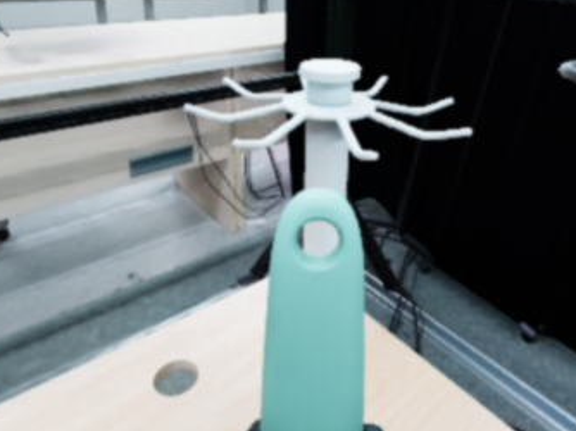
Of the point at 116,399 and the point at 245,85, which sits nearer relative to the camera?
the point at 116,399

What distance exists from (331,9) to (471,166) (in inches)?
25.70

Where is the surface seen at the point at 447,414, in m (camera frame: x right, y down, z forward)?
(0.181, 0.209, 0.556)

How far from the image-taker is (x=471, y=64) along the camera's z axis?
1.40 meters

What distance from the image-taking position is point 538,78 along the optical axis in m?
1.21

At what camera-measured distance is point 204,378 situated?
611mm

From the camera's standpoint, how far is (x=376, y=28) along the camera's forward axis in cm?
160.5

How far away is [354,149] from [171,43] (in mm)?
1627

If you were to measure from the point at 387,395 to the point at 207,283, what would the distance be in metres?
1.19

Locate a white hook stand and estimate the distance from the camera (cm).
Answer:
(328, 87), 18.0 cm

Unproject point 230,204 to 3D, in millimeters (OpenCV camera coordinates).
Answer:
(-201, -70, 1855)

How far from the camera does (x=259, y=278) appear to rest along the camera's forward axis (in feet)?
5.38

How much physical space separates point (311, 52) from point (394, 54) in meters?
0.38

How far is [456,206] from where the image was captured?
60.26 inches

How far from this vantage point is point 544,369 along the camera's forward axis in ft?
4.48

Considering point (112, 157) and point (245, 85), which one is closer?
point (245, 85)

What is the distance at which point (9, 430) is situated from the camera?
22.34 inches
